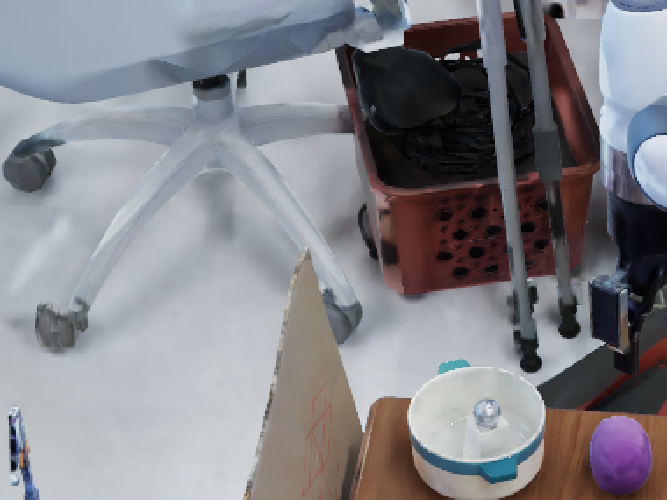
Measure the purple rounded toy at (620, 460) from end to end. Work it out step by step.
Actual size: about 7.0 cm
Edge pixels: (620, 416), (620, 494)
Size in pixels = 494 - 416 = 78 px
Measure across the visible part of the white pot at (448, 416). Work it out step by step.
Actual size: about 12.3 cm
Edge pixels: (409, 429), (545, 429)
Size in pixels = 545 - 409 = 136 px
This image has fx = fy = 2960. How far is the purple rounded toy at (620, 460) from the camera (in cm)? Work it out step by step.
Distance = focal length * actual size / size in pixels = 2960 * 7.0 / 78 = 265.6 cm
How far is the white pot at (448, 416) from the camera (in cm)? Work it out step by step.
Distance = focal length * actual size / size in pixels = 2960 * 12.3 / 136 = 267.7 cm
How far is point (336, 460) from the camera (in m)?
2.760
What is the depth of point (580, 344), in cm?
393.7
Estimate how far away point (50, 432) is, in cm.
381.6
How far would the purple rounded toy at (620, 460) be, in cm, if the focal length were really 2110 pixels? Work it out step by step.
Distance = focal length * actual size / size in pixels = 2110 * 7.0 / 78 = 189.4 cm
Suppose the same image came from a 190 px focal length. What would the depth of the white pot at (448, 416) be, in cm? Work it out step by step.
Distance = focal length * actual size / size in pixels = 190 * 12.3 / 136 = 17.2 cm
